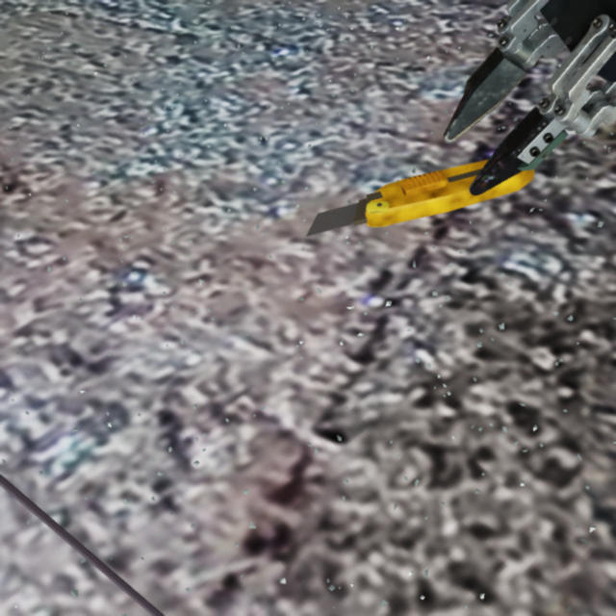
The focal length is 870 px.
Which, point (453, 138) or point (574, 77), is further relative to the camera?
point (453, 138)

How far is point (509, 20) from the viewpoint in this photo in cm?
48.2

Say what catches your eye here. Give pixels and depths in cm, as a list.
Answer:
- yellow utility knife (377,212): 50.6 cm
- thin dark wire (8,487): 42.6 cm

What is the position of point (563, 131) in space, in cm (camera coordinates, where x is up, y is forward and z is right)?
(9.3, 45.9, 13.5)

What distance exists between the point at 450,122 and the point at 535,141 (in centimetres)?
7.3

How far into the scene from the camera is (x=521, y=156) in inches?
18.29

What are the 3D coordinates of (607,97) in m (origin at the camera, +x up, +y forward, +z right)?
(0.110, 0.453, 0.156)

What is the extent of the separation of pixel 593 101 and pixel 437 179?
9.8 centimetres

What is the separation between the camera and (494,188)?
1.673 feet

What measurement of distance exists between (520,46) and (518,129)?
5.9cm

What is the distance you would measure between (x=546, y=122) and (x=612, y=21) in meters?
0.06

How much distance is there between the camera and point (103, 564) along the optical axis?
15.43 inches

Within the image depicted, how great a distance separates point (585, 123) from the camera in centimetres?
44.1

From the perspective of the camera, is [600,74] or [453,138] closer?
[600,74]

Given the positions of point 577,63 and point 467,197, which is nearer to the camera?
point 577,63

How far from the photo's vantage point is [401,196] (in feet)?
1.68

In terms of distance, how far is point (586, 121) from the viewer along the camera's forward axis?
0.44 metres

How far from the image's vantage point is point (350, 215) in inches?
20.30
